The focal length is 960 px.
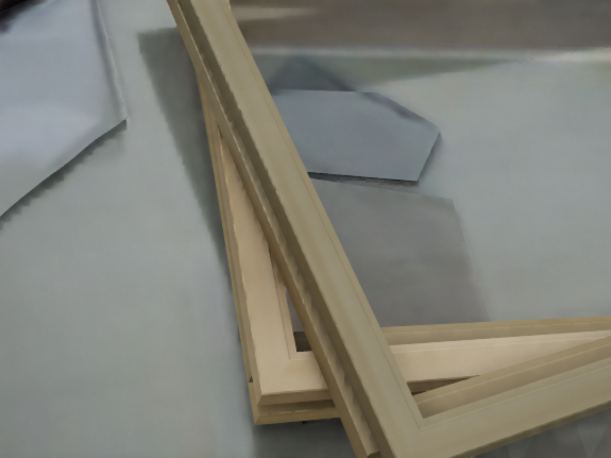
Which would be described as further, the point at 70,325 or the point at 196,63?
the point at 196,63

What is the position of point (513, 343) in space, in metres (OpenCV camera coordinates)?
(0.113, 0.062, 0.519)

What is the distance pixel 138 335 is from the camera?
1.761 feet

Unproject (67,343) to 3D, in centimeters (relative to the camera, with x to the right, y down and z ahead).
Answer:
(-13.0, 6.3, 52.4)

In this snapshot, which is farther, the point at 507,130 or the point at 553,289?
the point at 507,130

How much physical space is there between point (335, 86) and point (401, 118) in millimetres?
52

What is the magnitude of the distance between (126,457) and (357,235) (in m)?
0.20

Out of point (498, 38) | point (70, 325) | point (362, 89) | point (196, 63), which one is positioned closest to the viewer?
point (70, 325)

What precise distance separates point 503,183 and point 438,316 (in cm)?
12.6

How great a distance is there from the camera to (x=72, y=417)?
0.50 metres

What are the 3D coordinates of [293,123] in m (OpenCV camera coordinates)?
(-0.008, -0.071, 0.644)

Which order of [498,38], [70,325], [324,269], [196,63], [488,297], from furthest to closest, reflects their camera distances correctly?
[498,38]
[488,297]
[196,63]
[70,325]
[324,269]

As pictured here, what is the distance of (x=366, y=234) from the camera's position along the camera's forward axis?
0.61 meters

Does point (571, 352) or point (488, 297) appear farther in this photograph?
point (488, 297)

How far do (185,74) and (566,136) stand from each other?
11.05 inches

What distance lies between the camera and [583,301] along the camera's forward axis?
0.62 metres

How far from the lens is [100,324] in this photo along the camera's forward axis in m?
0.54

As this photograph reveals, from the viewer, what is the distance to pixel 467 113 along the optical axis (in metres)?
0.69

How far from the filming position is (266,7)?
70.1 cm

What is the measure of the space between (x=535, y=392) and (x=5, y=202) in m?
0.32

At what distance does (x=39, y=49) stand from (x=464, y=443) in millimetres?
374

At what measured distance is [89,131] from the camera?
0.60 m

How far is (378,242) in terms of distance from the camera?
60.7 centimetres
